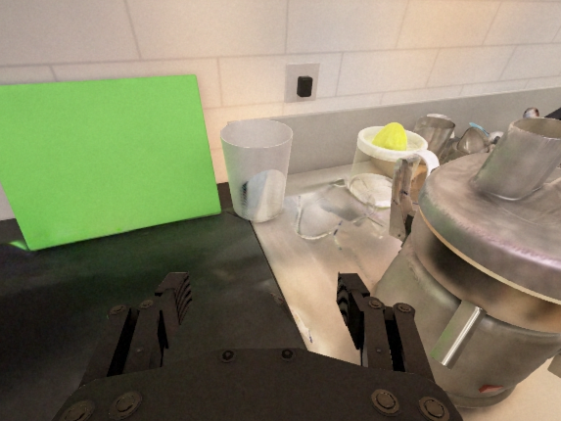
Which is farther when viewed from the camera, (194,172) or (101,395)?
(194,172)

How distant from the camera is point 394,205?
0.396 meters

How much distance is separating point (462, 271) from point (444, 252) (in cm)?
2.2

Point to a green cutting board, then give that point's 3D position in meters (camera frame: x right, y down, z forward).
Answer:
[110, 142], at (-0.342, -0.136, 0.509)

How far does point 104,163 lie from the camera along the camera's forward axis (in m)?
0.513

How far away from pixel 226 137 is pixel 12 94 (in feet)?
1.236

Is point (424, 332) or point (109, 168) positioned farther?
point (109, 168)

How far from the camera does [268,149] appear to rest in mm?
481

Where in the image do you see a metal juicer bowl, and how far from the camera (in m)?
[453,274], 0.256 m

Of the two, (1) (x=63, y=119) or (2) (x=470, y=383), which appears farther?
(1) (x=63, y=119)

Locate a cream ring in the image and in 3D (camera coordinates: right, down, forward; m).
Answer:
(500, 279), at (0.181, 0.057, 0.221)

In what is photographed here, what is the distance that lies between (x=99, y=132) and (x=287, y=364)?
1.945ft

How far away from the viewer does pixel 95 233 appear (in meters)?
0.533

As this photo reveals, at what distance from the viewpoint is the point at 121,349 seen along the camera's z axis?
3.72 inches

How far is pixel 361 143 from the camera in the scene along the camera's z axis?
0.623 meters

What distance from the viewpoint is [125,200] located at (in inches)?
21.28

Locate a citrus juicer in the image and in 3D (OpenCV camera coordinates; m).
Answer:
(377, 138), at (0.228, -0.171, 0.632)

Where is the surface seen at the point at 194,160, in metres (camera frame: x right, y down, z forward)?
(-0.193, -0.112, 0.572)

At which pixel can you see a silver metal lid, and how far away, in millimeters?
(534, 250), 202 millimeters

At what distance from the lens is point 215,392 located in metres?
0.061

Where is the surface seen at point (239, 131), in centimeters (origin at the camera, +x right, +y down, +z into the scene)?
(-9.4, -17.8, 58.8)

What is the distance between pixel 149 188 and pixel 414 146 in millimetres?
624

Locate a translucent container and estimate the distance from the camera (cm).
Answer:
(271, 140), 60.8 cm
